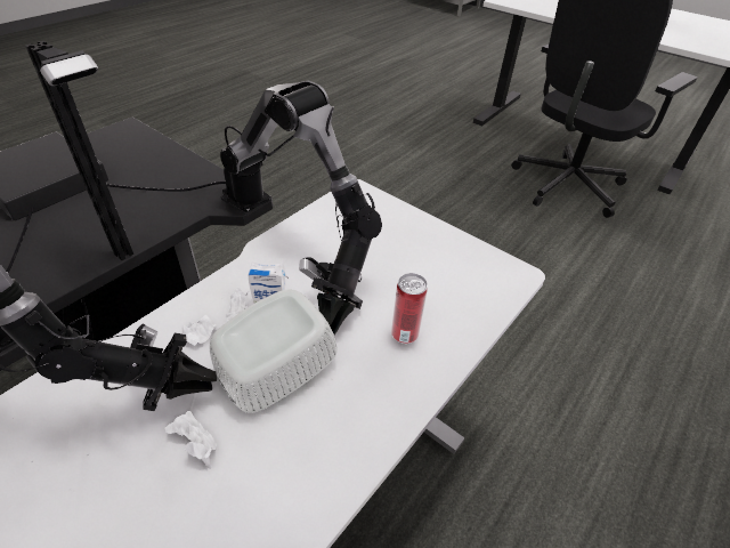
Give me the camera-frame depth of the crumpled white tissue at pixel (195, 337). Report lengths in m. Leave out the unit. 0.93
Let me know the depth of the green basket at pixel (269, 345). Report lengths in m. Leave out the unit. 0.80
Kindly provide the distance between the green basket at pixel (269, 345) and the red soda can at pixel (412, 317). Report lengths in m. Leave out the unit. 0.27
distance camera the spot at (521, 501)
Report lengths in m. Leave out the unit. 1.48
